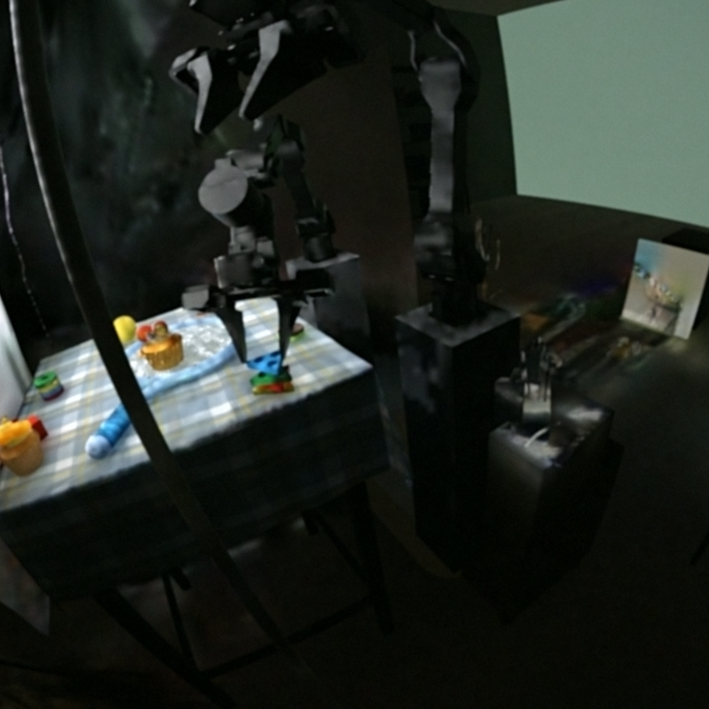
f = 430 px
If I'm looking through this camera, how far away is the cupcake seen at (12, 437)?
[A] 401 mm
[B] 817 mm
[A]
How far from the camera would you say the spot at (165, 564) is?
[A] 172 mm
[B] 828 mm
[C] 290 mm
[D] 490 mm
[D]
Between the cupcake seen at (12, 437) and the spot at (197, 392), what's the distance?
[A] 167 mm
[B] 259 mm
[B]
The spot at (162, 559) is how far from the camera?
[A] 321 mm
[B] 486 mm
[B]
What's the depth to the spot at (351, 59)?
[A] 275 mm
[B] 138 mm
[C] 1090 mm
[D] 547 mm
[A]
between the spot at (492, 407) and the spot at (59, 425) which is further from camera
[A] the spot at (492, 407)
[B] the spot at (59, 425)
[A]
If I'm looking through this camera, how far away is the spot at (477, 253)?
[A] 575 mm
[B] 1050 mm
[A]
